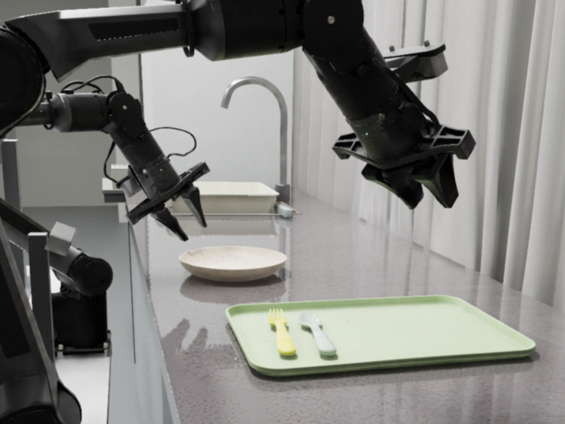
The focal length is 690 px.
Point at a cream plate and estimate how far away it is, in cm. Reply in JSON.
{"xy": [252, 262], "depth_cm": 133.1}
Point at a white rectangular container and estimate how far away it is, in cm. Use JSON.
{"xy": [228, 205], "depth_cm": 190.9}
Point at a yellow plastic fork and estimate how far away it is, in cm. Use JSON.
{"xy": [289, 347], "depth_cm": 85.2}
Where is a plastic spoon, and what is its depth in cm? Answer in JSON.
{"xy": [319, 336], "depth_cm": 88.9}
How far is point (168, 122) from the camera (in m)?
2.413
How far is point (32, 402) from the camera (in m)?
0.522
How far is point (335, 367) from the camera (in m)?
0.801
